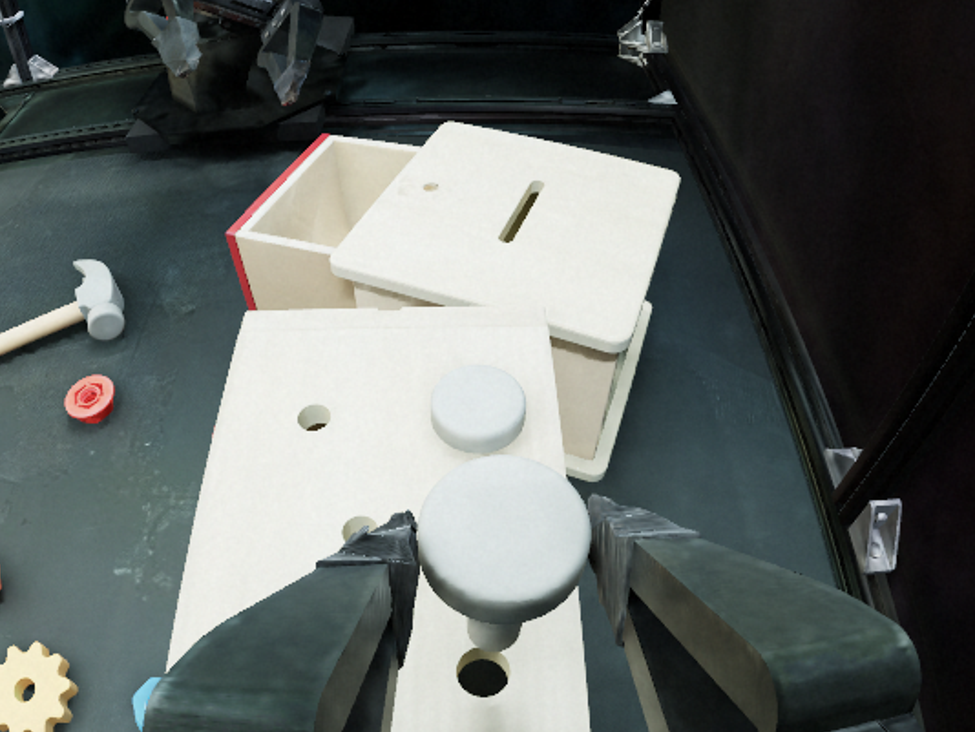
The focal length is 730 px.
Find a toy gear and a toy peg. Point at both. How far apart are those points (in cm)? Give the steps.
Toy gear: pixel (53, 683), depth: about 30.5 cm
Toy peg: pixel (523, 548), depth: about 13.3 cm
Gap in the image plane: about 24.0 cm
Depth gap = 30.5 - 13.3 = 17.2 cm
Distance = sqrt(gap in the image plane^2 + depth gap^2) = sqrt(24.0^2 + 17.2^2) = 29.5 cm
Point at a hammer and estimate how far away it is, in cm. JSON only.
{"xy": [103, 302], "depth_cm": 45.9}
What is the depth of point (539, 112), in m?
0.638
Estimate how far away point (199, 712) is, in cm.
6.9
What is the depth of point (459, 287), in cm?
33.0
